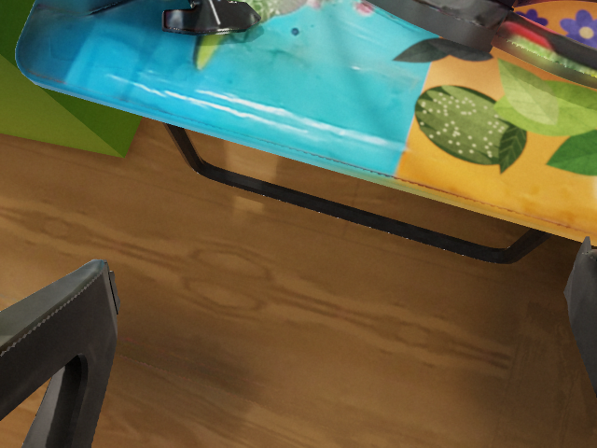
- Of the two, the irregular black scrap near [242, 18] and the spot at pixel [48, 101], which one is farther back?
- the spot at pixel [48, 101]
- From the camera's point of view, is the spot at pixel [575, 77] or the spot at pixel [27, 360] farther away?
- the spot at pixel [575, 77]
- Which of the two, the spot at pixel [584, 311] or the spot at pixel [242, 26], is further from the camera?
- the spot at pixel [242, 26]
